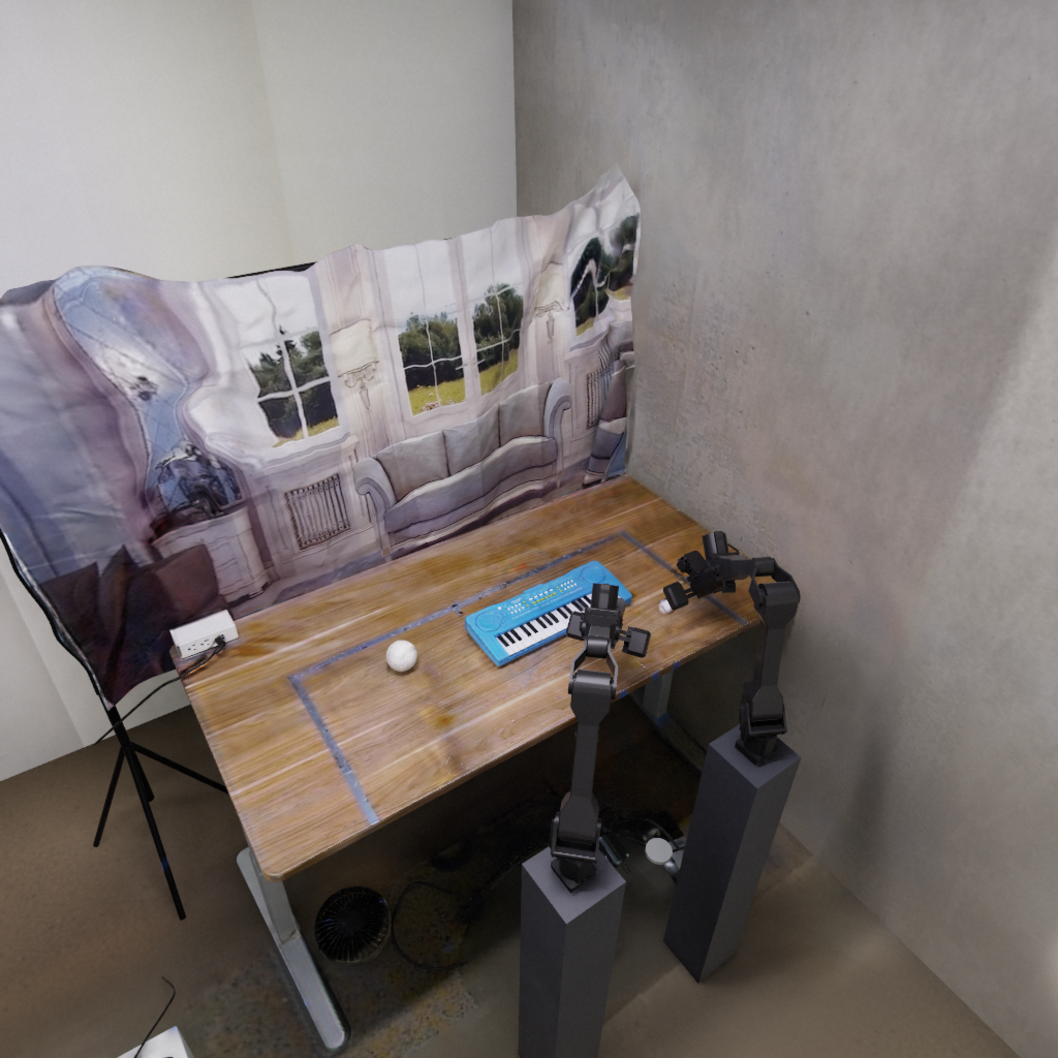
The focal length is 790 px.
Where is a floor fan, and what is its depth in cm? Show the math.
Location: (365, 921)
Opposite edges: (319, 909), (386, 943)
Apparent size = √((386 − 319)² + (943 − 909)²) = 75 px
Physical size ≈ 21.2 cm
Distance = focal length × physical size ÷ apparent size = 790 × 21.2 ÷ 75 = 223.3 cm
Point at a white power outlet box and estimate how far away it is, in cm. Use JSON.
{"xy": [217, 625], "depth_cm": 194.2}
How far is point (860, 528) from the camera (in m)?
1.915
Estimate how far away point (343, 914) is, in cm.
219.7
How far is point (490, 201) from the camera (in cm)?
264.0
